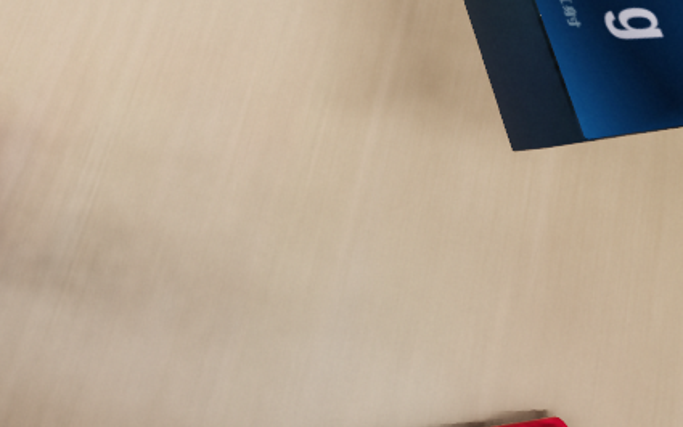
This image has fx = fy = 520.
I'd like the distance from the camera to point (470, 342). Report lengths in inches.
12.8 in from the camera.
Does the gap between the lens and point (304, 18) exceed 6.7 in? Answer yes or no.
yes
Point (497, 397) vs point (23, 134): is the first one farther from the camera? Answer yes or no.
yes
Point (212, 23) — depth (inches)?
Around 11.4 in.
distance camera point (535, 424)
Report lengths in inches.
The camera is 12.6 in from point (535, 424).
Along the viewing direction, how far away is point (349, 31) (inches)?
12.5 in, roughly.
